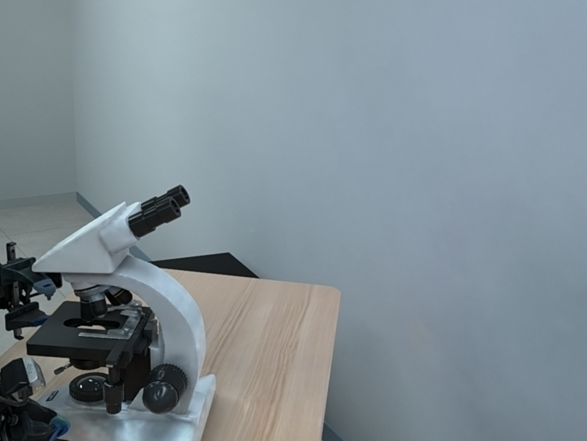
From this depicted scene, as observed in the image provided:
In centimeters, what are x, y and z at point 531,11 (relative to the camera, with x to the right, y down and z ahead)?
(49.9, -43.8, 134.7)

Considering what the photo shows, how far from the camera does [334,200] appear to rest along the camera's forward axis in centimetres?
201.8

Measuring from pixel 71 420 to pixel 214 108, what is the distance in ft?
6.137

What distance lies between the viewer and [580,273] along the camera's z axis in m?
1.315

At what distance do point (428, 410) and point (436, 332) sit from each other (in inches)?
9.09

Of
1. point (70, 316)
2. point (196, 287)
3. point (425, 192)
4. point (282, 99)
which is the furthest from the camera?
point (282, 99)

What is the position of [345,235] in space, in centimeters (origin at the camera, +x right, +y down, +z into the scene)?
(15.9, 4.6, 198.9)

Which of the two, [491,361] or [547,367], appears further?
[491,361]

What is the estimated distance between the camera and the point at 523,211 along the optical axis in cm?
141.9

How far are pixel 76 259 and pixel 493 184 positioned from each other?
98.2 centimetres

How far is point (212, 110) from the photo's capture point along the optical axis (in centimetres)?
266.9

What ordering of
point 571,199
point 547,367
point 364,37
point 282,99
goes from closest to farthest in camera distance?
1. point 571,199
2. point 547,367
3. point 364,37
4. point 282,99

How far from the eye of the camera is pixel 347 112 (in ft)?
6.266

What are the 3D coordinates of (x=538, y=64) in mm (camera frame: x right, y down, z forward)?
(513, -326, 1348)

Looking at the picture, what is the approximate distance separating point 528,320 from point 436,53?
2.208ft

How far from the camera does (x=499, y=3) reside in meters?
1.413

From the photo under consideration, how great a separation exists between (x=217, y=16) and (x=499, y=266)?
1595 millimetres

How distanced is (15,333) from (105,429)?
255 millimetres

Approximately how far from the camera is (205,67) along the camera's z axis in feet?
8.804

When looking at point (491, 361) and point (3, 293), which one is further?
point (491, 361)

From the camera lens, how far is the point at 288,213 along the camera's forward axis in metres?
2.255

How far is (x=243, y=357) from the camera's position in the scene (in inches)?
48.71

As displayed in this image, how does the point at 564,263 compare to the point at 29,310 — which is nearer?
the point at 29,310
